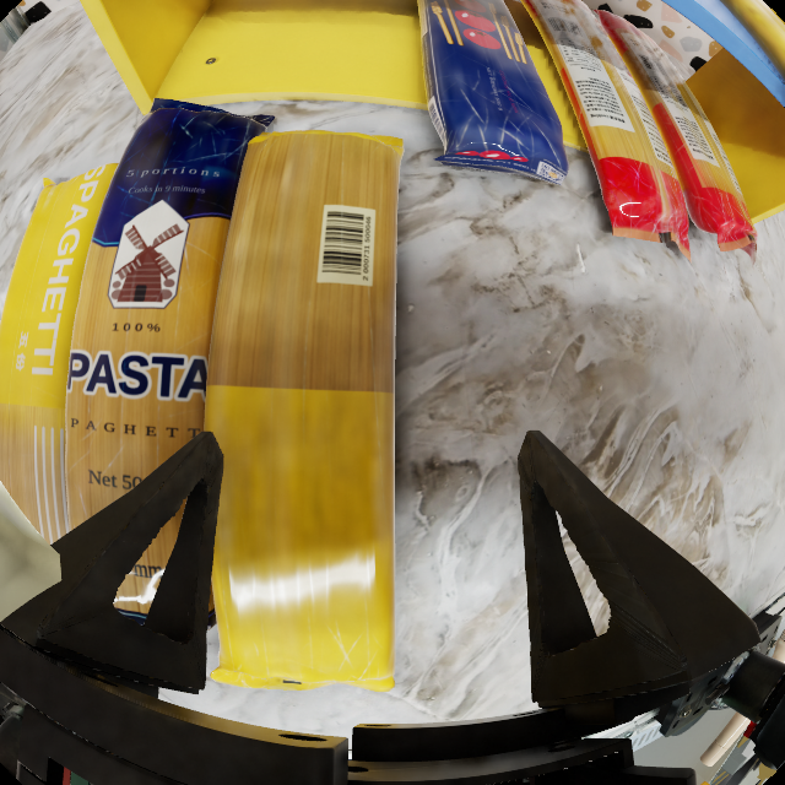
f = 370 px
(1) How much farther forward along the gripper's axis is the pasta bag at pixel (177, 238) than the fingertips (mm)?
Solution: roughly 78 millimeters
(2) Is the target, the red spaghetti bag at pixel (624, 184), left or right of where the fingers are?
Solution: right
(3) Quick one: lateral offset from the jaws to the yellow pasta bag at pixel (323, 191) (mm)?
Solution: 23 millimeters left
(4) Along the direction of approach, how far does the dark blue pasta bag at pixel (516, 125) lie ahead of the tips (mm)?
Solution: roughly 132 millimeters
(5) Hey, is pixel (532, 256) within 60 millimeters of your fingertips right now?
Solution: no
(6) the depth at the yellow pasta bag at pixel (323, 191) (mm)?
Solution: roughly 148 millimeters
(7) To get my fingers lined up with the dark blue pasta bag at pixel (516, 125), which way and how far do I move sideways (mm)?
Solution: 70 millimeters right
